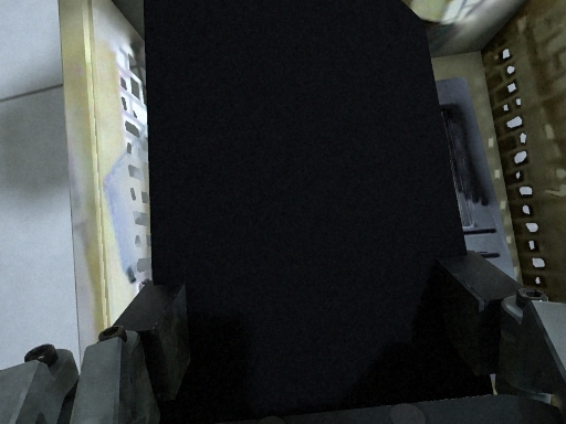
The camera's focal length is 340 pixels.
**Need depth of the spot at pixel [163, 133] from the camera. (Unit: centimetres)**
about 10.5 cm

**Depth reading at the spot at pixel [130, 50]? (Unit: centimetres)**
about 22.2 cm

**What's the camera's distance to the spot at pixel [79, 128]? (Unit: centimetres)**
about 17.2 cm

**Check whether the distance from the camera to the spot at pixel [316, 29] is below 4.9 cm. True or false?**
false

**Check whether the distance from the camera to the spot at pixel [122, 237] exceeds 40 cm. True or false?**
false

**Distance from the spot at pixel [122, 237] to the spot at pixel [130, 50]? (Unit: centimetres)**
about 12.6 cm

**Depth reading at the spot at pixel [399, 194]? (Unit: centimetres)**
about 10.0 cm

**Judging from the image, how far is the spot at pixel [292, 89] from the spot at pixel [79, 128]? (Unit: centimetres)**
about 12.5 cm

